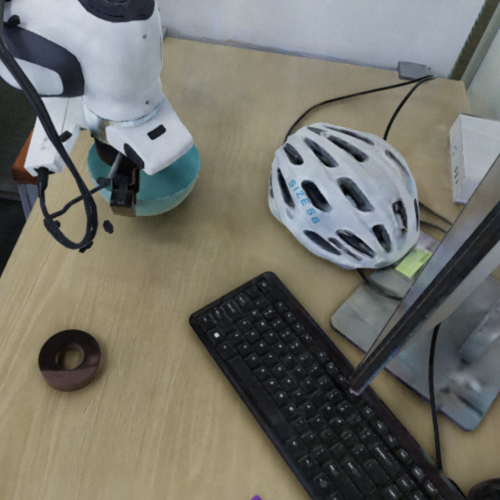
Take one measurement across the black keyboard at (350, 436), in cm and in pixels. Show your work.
Actual size ≈ 14.0 cm
Edge pixels: (298, 480), (386, 406)
Size in pixels = √((386 − 298)² + (480 − 406)²) = 115 px
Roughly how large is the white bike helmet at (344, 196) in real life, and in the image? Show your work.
Actual size ≈ 21.7 cm
Edge pixels: (268, 196), (417, 196)
Size in pixels = 417 − 268 = 149 px
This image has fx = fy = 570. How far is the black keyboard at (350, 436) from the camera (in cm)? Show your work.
Depth = focal length × actual size / size in pixels = 570 × 14.0 / 115 = 69.4 cm
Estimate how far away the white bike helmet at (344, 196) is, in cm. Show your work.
Depth = focal length × actual size / size in pixels = 570 × 21.7 / 149 = 83.0 cm
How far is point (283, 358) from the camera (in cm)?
72.1
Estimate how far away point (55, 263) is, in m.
0.817
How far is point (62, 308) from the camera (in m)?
0.770
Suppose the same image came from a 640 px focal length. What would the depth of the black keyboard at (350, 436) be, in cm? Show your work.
Depth = focal length × actual size / size in pixels = 640 × 14.0 / 115 = 77.9 cm
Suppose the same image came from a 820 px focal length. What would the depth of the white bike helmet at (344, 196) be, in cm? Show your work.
Depth = focal length × actual size / size in pixels = 820 × 21.7 / 149 = 119.4 cm
